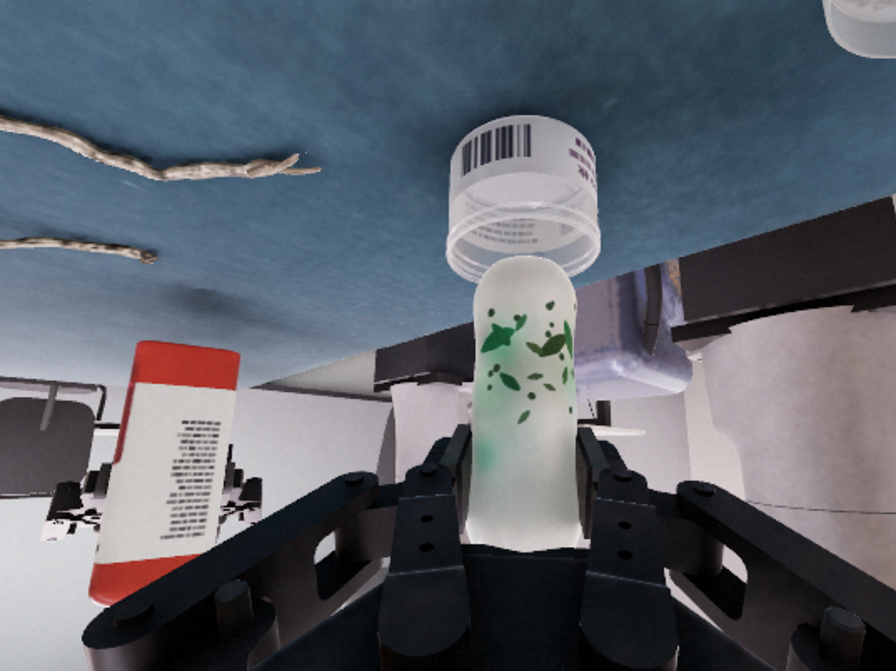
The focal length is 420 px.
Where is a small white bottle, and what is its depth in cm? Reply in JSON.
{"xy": [531, 498], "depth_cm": 12.4}
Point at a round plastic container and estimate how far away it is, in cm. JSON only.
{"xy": [508, 204], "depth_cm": 13.0}
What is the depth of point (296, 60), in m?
0.121
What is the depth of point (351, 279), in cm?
27.5
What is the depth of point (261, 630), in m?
0.072
